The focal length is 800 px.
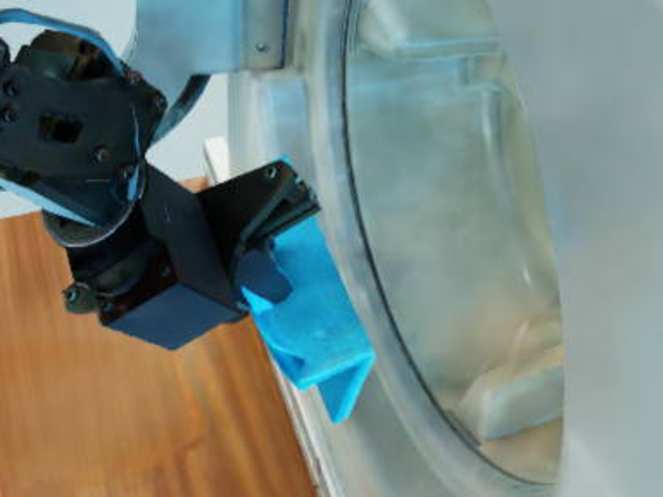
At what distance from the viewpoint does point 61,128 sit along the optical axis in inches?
8.62

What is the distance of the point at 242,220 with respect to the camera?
0.279 meters

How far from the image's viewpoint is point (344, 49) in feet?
1.299

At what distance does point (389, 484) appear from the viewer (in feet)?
1.190

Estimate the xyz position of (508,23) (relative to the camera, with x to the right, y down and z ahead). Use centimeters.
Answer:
(3.9, -4.9, 17.3)

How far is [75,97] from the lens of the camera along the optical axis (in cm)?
21.2

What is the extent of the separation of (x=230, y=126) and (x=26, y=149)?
302 millimetres

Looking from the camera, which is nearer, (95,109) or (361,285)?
(95,109)

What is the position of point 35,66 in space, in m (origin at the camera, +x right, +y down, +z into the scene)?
(-0.084, -0.052, 0.228)

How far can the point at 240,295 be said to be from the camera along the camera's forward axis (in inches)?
13.11

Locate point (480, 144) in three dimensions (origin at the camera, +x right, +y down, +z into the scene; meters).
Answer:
(0.084, -0.058, 0.443)

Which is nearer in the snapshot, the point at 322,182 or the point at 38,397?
the point at 322,182

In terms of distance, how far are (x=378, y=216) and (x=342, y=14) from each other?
0.364 ft

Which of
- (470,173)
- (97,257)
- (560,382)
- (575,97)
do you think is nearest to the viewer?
(575,97)

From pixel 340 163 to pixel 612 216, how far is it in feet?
0.910

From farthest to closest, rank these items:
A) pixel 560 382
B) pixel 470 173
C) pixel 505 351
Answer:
pixel 470 173
pixel 505 351
pixel 560 382

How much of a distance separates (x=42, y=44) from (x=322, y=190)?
22.1 cm

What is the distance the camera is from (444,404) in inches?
15.12

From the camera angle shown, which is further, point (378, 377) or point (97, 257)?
point (378, 377)

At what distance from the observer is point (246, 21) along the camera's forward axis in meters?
0.381

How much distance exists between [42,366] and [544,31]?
1.371 ft

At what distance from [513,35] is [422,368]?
0.254 meters

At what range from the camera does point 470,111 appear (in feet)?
1.432
